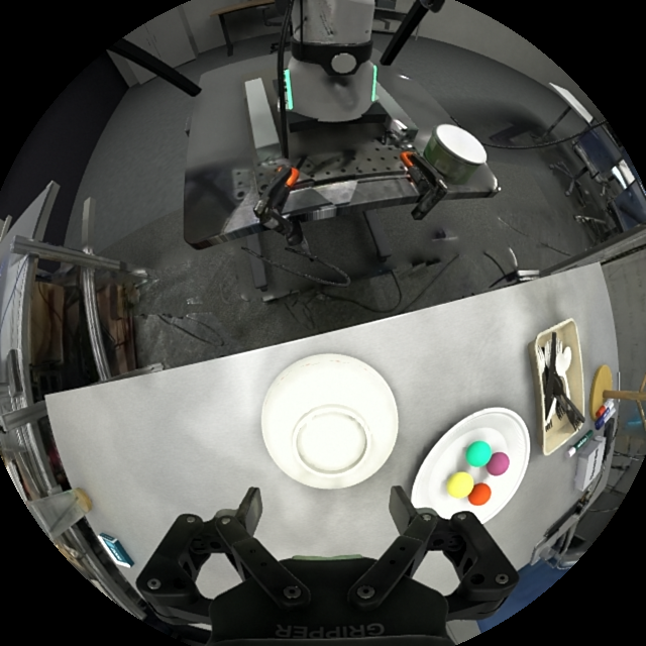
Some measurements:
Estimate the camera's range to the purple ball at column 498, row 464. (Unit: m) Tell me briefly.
Close to 0.242 meters.
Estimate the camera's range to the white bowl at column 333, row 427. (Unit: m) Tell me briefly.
Close to 0.219 meters.
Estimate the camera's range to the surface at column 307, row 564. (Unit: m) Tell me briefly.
Close to 0.062 meters.
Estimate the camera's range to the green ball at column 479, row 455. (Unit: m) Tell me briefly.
Close to 0.243 meters.
